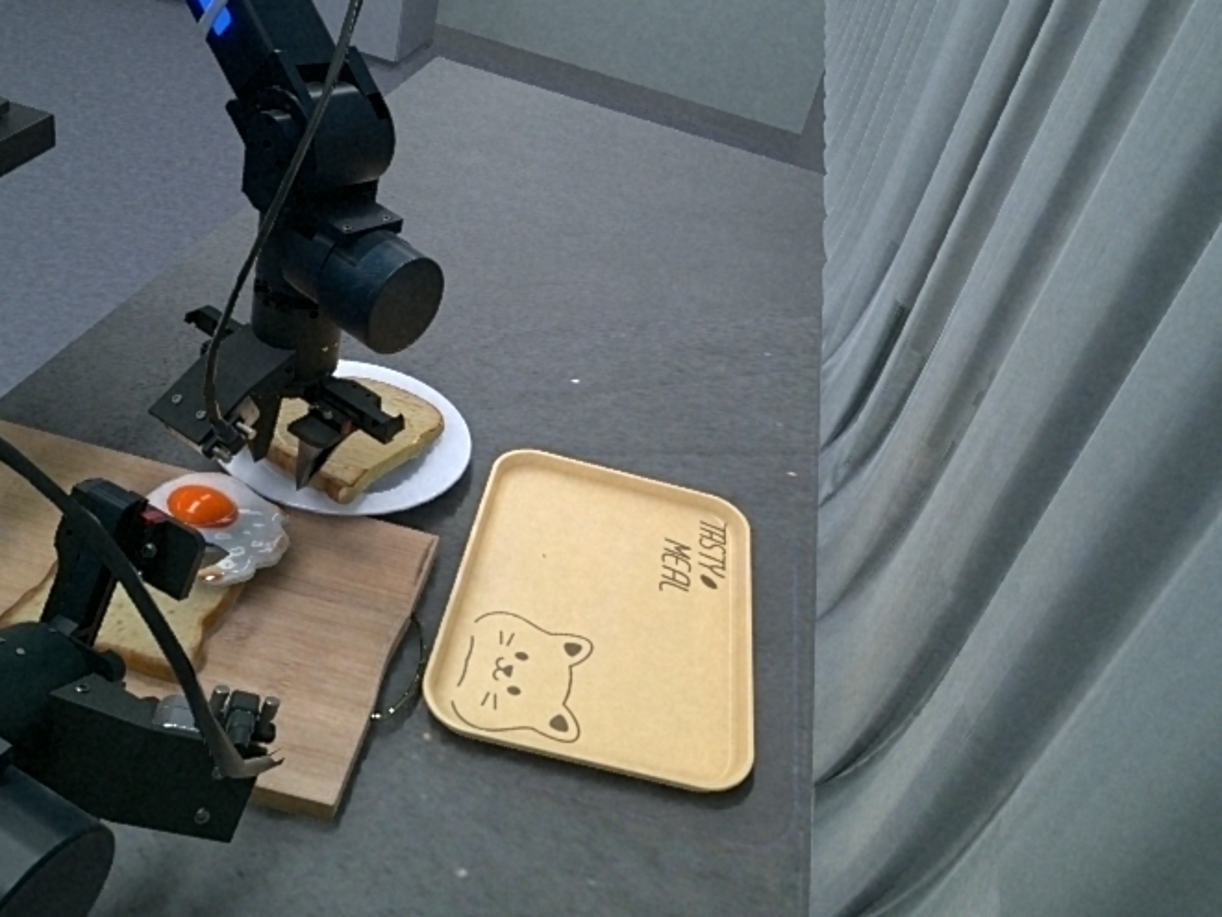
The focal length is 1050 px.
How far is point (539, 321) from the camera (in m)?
1.099
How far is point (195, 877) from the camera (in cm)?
54.8
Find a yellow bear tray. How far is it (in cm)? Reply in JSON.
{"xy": [574, 632], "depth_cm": 75.0}
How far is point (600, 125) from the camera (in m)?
1.633
